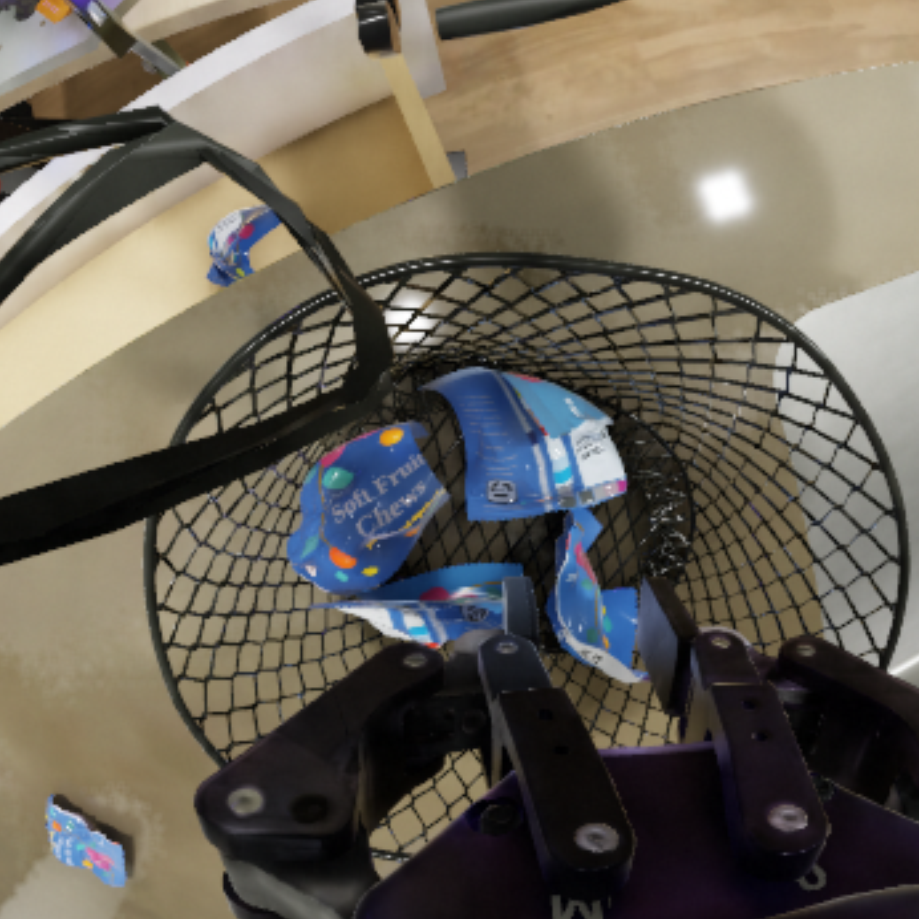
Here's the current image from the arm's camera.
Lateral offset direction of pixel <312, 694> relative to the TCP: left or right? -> left
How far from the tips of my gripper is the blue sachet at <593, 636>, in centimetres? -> 4.1 cm
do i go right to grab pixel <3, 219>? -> no
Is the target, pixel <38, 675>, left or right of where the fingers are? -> left
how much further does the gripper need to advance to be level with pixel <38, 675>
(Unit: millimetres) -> 82 mm
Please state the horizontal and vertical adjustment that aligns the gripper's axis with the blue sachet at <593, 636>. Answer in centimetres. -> right 0.9 cm / down 2.6 cm
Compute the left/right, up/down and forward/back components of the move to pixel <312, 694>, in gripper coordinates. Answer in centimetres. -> left 11.1 cm / down 9.0 cm / forward 8.0 cm
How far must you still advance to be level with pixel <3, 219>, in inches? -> 4.9 in
